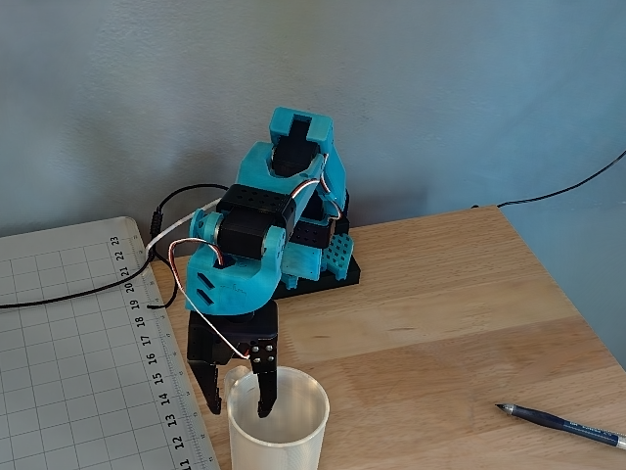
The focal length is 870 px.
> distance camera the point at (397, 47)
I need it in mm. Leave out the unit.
985
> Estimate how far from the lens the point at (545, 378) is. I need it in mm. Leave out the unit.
858
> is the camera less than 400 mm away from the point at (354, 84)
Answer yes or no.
No.
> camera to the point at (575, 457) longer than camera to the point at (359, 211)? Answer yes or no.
No.
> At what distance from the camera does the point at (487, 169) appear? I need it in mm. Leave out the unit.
1142
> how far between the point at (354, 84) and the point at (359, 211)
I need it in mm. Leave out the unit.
188
